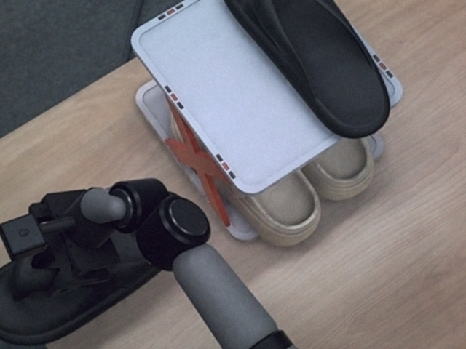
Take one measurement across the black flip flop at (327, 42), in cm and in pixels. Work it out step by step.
Actual size ≈ 10.0 cm
Edges: (285, 78), (350, 24)
Apparent size = sqrt((350 - 285)^2 + (78 - 24)^2) = 85 px
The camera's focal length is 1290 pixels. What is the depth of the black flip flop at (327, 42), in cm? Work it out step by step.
Distance = focal length * actual size / apparent size = 1290 * 10.0 / 85 = 151.8 cm
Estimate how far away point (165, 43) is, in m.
1.570
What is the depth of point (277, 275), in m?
1.637
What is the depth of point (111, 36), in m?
2.473
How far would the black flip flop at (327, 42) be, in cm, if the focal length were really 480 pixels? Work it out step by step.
Distance = focal length * actual size / apparent size = 480 * 10.0 / 85 = 56.5 cm
